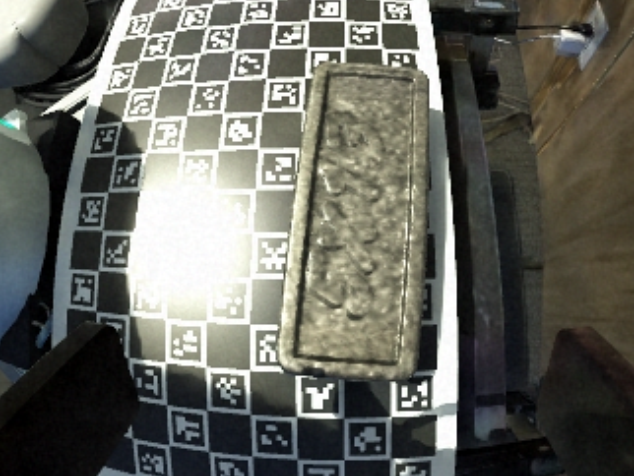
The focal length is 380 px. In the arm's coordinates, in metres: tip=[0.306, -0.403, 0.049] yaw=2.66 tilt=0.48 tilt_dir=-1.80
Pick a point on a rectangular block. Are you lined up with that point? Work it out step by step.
Rectangular block: pixel (379, 231)
Spot straight below the gripper: (362, 329)
Error right in the image: about 0.006 m
Error up in the image: about 0.036 m
Image right, in the arm's axes = (cos(yaw), sin(yaw)) = (cos(2.66), sin(2.66)) = (-0.886, 0.463)
Image up, in the arm's axes = (-sin(yaw), cos(yaw)) = (-0.463, -0.886)
Move = error right * image right + error up * image up = 0.006 * (-0.886, 0.463) + 0.036 * (-0.463, -0.886) = (-0.022, -0.029) m
Goal = tip + move = (0.306, -0.403) + (-0.022, -0.029) = (0.284, -0.432) m
Length of the move = sqrt((-0.022)^2 + (-0.029)^2) = 0.036 m
Lined up (within 0.02 m)? 0.036 >= 0.02, so no
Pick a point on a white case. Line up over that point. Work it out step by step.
White case: pixel (22, 28)
Spot straight below the gripper: (362, 329)
Error right in the image: about -0.298 m
Error up in the image: about 0.221 m
Image right, in the arm's axes = (cos(yaw), sin(yaw)) = (cos(2.66), sin(2.66)) = (-0.886, 0.463)
Image up, in the arm's axes = (-sin(yaw), cos(yaw)) = (-0.463, -0.886)
Move = error right * image right + error up * image up = -0.298 * (-0.886, 0.463) + 0.221 * (-0.463, -0.886) = (0.162, -0.334) m
Goal = tip + move = (0.306, -0.403) + (0.162, -0.334) = (0.468, -0.737) m
Length of the move = sqrt(0.162^2 + (-0.334)^2) = 0.371 m
Lined up before the move (within 0.02 m)? 0.371 >= 0.02, so no
